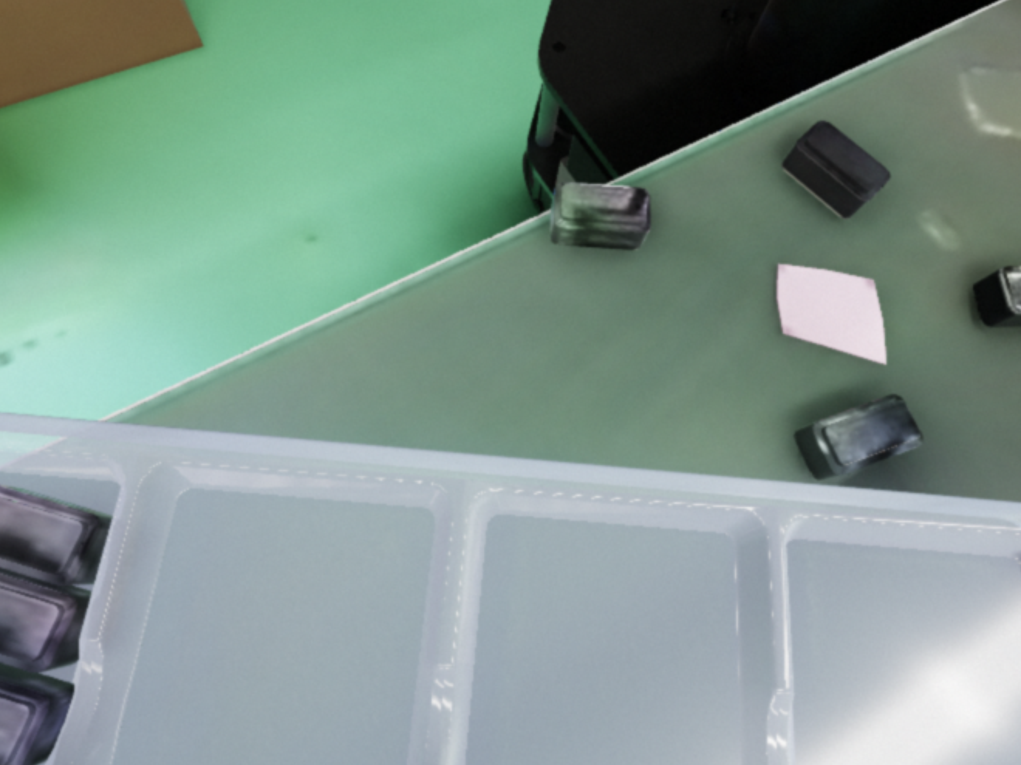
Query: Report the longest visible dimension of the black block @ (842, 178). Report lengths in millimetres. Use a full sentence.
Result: The true length of the black block @ (842, 178), not its pixel size, is 27 mm.
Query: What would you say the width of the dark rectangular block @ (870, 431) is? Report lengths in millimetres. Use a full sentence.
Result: The real-world width of the dark rectangular block @ (870, 431) is close to 14 mm.
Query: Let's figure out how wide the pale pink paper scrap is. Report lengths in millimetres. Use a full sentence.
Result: Width-wise, the pale pink paper scrap comes in at 31 mm.
